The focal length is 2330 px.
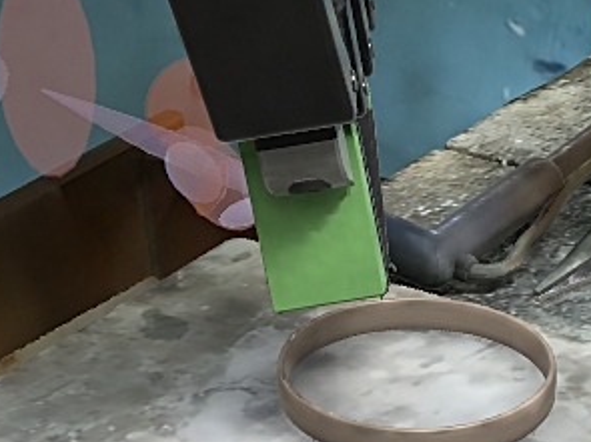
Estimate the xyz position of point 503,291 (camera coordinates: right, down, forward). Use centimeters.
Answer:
(5.3, 1.8, 59.3)

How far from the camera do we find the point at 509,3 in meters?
0.951

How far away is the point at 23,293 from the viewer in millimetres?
915

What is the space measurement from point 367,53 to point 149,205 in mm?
490

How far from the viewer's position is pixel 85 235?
3.088 feet

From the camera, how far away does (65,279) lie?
0.935 metres

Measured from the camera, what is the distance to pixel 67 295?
36.92 inches

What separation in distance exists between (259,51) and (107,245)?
0.537 metres

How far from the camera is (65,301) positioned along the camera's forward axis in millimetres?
937

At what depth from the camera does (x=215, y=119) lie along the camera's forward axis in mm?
436

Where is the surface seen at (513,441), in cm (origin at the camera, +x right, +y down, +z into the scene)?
(4.6, 4.7, 49.9)

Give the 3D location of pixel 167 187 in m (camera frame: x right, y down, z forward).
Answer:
(-0.053, -0.014, 0.958)

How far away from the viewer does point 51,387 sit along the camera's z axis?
20.77 inches

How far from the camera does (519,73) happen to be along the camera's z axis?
962mm

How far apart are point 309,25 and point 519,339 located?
140 mm
